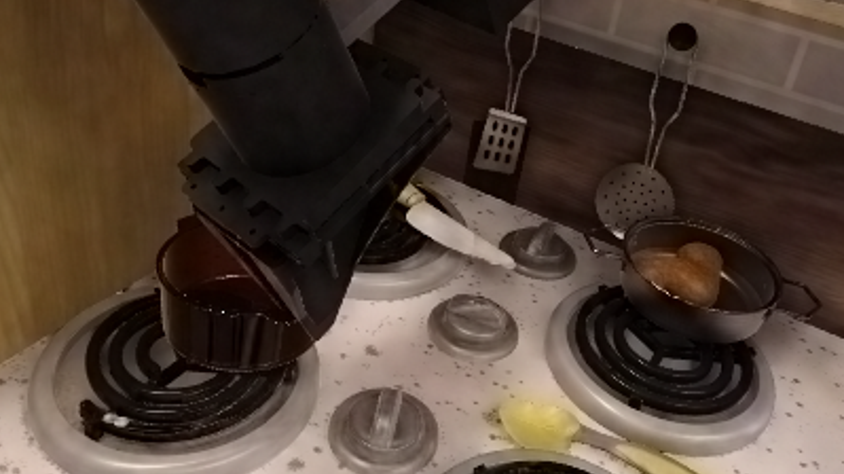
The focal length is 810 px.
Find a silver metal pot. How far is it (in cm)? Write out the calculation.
Location: (756, 286)
Endpoints: (590, 226), (769, 316)
Apparent size = √((769 - 590)² + (316 - 226)²) = 200 px
True size ≈ 11.7 cm
Distance = focal length · true size / apparent size = 810 · 11.7 / 200 = 47.4 cm
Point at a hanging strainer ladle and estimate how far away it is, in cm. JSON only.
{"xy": [618, 178], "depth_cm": 55.0}
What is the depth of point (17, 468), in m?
0.349
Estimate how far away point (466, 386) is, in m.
0.435
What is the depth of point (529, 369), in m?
0.454
